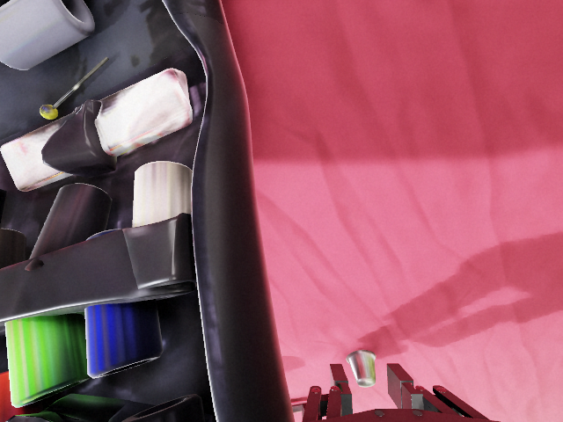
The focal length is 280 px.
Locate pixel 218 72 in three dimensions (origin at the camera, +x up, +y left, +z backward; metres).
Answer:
(0.032, 0.014, -0.065)

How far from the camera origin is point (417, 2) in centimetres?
8.0

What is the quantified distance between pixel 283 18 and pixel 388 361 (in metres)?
0.209

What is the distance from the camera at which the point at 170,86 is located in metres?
0.071

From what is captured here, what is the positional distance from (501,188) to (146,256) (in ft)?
0.434

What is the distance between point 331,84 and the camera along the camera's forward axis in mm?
93

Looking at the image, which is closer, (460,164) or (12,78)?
(12,78)

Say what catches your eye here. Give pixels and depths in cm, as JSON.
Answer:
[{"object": "thimble", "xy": [365, 373], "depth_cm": 17.5}]

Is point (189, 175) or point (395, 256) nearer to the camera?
point (189, 175)

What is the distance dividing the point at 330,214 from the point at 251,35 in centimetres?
7.3

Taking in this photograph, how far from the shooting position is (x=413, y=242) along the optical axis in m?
0.132

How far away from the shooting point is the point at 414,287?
150 millimetres

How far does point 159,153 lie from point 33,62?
0.045 metres

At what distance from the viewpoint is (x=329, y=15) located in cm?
8.2

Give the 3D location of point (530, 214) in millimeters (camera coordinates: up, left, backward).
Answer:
(-2, -108, -123)

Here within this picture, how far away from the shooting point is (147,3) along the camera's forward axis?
2.93 inches

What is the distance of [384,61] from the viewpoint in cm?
8.9

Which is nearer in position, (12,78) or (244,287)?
(244,287)
